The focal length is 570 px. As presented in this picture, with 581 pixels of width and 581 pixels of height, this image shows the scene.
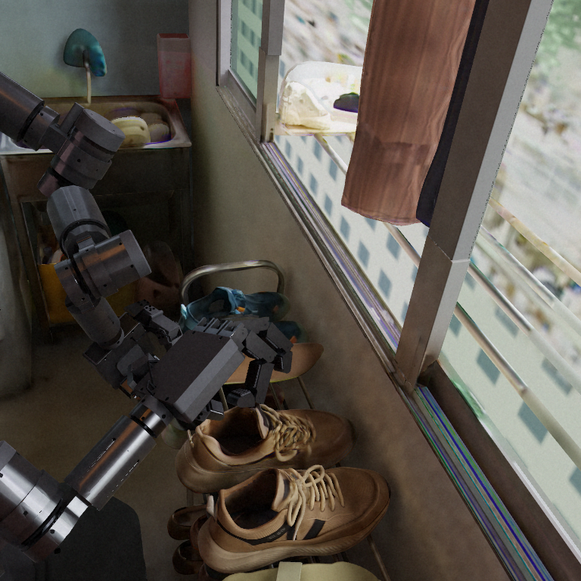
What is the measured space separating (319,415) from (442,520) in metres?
0.279

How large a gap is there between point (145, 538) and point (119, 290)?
902 millimetres

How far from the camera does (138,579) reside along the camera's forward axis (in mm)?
1142

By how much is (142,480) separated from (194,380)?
1302mm

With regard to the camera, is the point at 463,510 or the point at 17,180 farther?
the point at 17,180

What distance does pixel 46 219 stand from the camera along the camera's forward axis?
237.6cm

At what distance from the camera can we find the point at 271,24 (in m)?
1.265

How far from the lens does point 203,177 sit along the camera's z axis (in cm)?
218.3

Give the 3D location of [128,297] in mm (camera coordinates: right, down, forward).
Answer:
(-619, 27, 2184)

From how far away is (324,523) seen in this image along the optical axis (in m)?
0.804

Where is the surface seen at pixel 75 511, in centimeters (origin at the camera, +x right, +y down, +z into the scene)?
(-21.7, 22.2, 57.7)

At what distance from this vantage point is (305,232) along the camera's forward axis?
114.3cm

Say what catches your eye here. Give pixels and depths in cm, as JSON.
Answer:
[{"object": "tan sneaker", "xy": [330, 512], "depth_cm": 81.3}]

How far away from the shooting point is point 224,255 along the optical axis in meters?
1.979

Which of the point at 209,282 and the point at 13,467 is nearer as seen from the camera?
the point at 13,467

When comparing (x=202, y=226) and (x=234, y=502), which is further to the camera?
(x=202, y=226)

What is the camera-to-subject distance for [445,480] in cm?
72.7

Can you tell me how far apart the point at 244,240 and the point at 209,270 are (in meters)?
0.479
